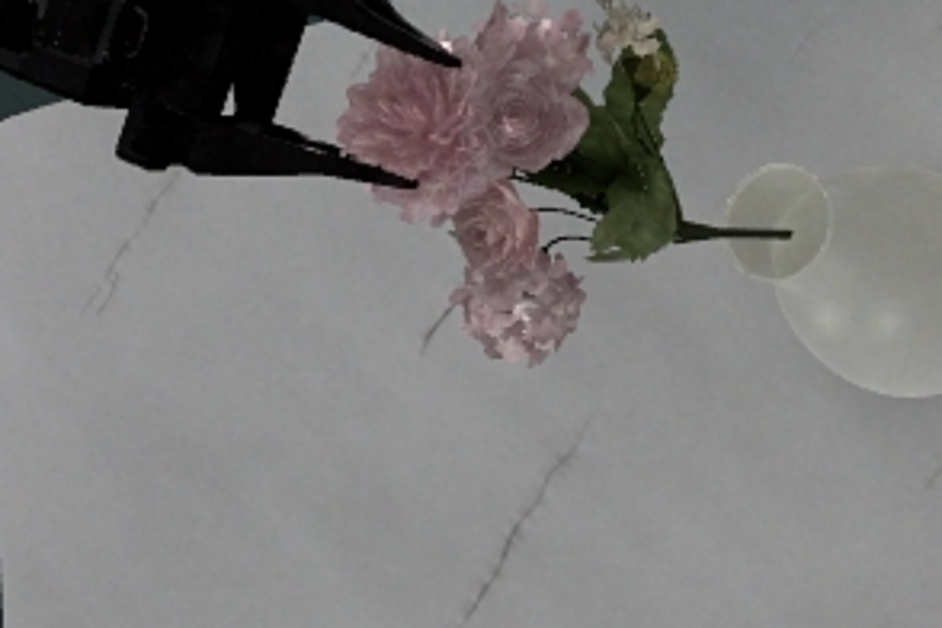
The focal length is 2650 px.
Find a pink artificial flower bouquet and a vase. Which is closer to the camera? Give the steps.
Pink artificial flower bouquet: at (402, 104), depth ≈ 95.4 cm
Vase: at (901, 309), depth ≈ 122.2 cm
Depths: 95.4 < 122.2
Closer: pink artificial flower bouquet
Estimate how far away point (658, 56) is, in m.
0.996
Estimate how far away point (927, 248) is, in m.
1.223
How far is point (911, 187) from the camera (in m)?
1.242
